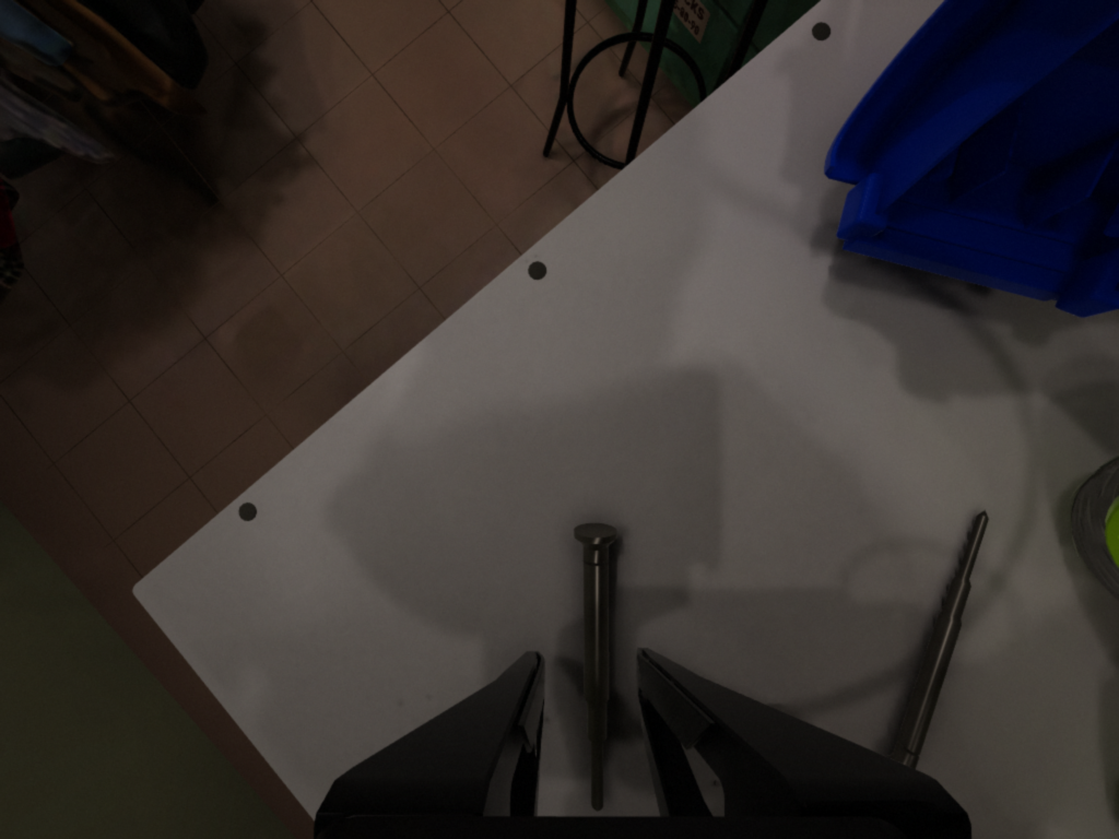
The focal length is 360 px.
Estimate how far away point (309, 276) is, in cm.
113.3
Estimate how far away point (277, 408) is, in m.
1.129
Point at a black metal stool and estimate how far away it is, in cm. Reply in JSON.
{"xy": [566, 59], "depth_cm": 80.7}
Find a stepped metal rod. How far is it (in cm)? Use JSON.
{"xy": [942, 635], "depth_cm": 12.7}
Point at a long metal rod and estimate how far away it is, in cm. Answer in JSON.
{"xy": [595, 696], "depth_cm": 12.5}
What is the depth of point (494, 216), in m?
1.125
